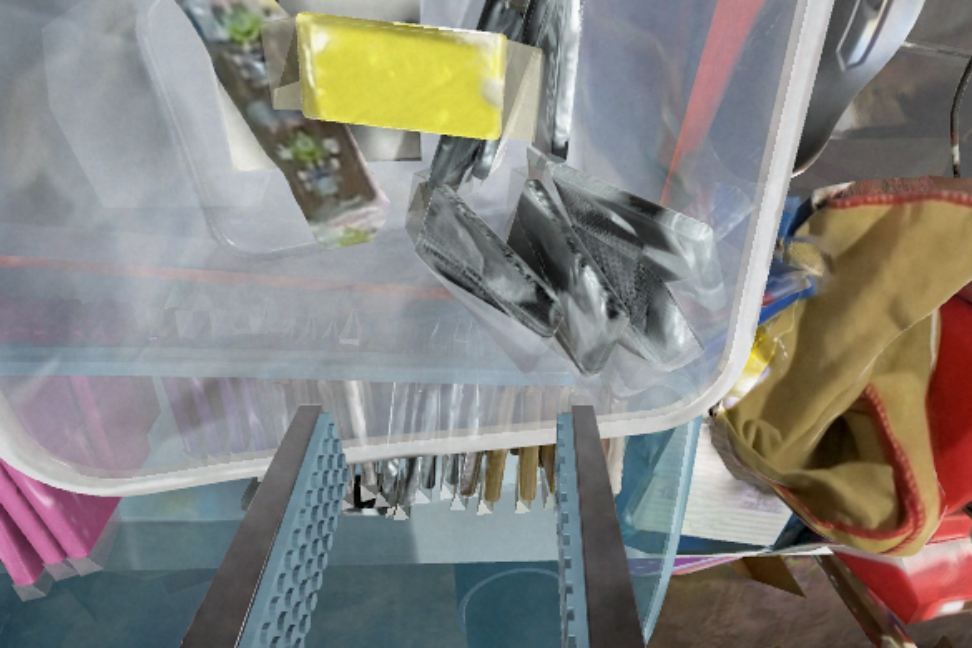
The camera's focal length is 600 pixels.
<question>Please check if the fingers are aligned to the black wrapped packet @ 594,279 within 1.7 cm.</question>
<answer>No</answer>
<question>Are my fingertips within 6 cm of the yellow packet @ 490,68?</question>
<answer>No</answer>
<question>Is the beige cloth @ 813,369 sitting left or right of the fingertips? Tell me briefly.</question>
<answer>Confirmed: right.</answer>
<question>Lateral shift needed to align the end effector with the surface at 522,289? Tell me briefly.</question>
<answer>Something like 1.6 cm right.</answer>
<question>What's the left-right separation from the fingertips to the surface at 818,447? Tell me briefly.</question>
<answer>Should be 19.0 cm right.</answer>
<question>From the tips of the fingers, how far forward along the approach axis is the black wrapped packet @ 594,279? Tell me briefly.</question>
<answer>About 5.6 cm, forward only.</answer>
